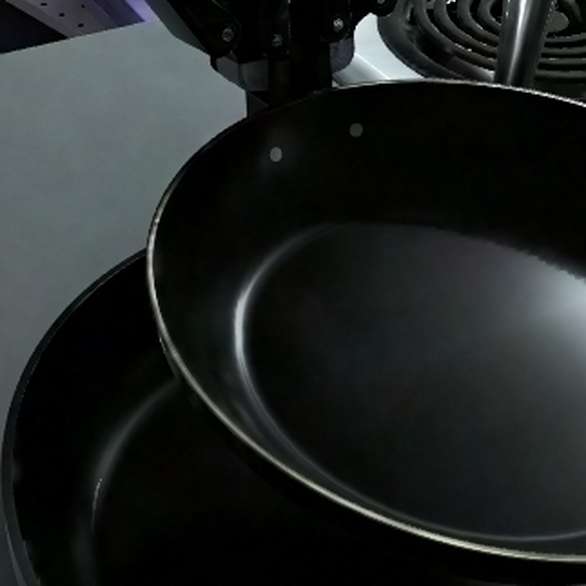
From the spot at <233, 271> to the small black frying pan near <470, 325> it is 3.0 inches.
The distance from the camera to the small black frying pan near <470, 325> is 15.3 inches.
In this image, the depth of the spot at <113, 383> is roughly 17.9 inches.
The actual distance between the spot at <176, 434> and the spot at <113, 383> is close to 1.2 inches.
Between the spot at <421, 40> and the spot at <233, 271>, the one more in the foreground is the spot at <233, 271>.
